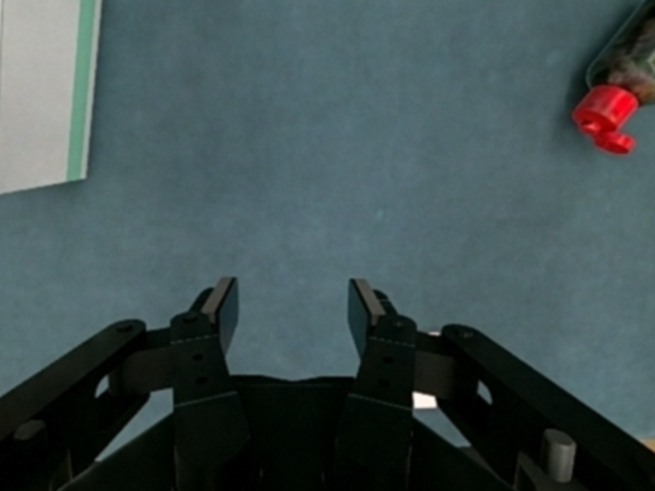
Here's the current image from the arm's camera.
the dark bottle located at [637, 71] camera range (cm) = 24
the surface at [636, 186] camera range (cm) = 31
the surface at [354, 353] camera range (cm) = 33
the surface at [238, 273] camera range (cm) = 29
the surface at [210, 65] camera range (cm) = 24
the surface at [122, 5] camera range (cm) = 22
